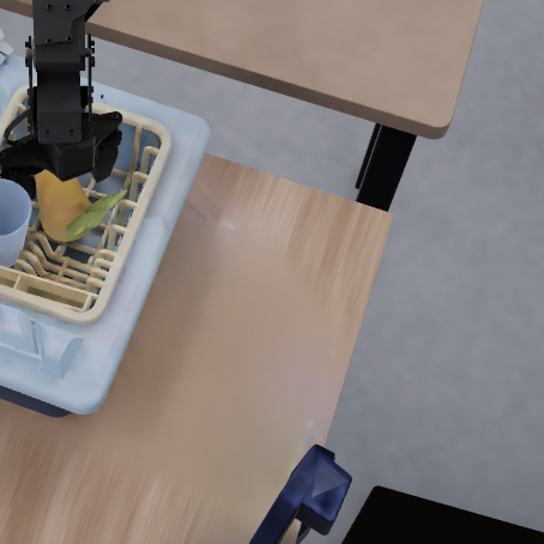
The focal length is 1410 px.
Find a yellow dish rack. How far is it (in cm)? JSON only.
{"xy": [62, 303], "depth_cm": 103.5}
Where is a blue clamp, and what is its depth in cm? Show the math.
Position in the image: (307, 495)
Edge pixels: (280, 491), (333, 523)
Size in the image = sqrt((333 - 280)**2 + (523 - 491)**2) = 62 px
Physical size ~ 4.3 cm
Distance = focal length * physical size / size in the image = 1410 * 4.3 / 62 = 97.8 cm
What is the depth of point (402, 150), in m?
1.399
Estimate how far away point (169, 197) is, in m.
1.095
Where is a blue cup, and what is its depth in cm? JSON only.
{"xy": [0, 222], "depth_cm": 109.1}
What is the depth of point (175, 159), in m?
1.112
